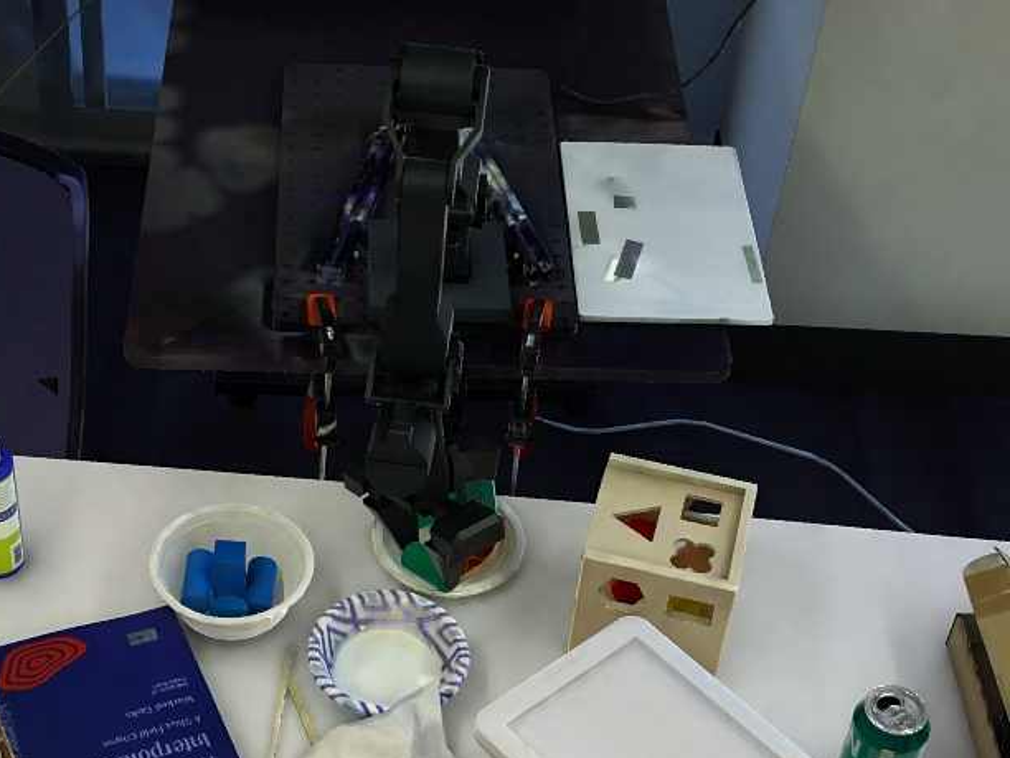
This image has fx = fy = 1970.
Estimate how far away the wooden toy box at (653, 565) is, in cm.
173.6
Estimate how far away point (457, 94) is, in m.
1.621
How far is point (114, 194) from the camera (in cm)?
357.7
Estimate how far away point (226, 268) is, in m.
2.033
